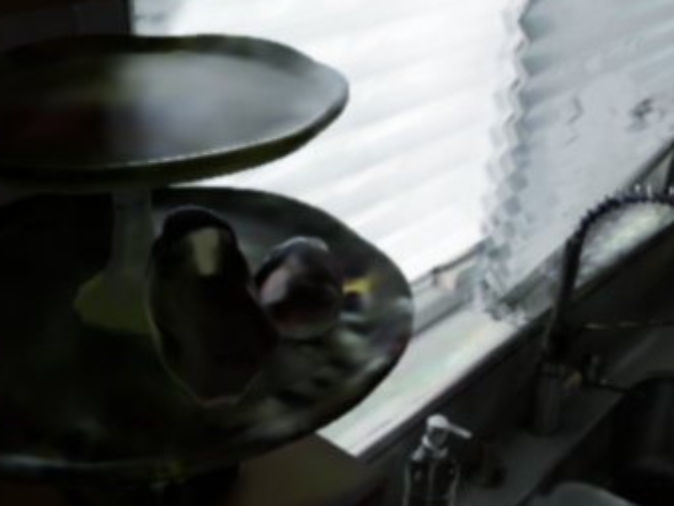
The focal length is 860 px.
Input: depth of pixel (x=283, y=225) relative to the tiered cake stand at (x=181, y=87), how much more
In centimeters, please.
Output: Pixel (x=283, y=225) is 12.8 cm farther back.
Input: Estimate depth: the clear glass soap bottle at (x=426, y=490). In centimeters, please.
Output: The clear glass soap bottle at (x=426, y=490) sits about 114.3 cm away.
Input: Pixel (x=241, y=376) and pixel (x=133, y=334): which one is nearer to the camera?
Output: Pixel (x=241, y=376) sits closer.
Input: Estimate depth: pixel (x=518, y=388). In centimeters, please.
Output: Around 149.3 cm.
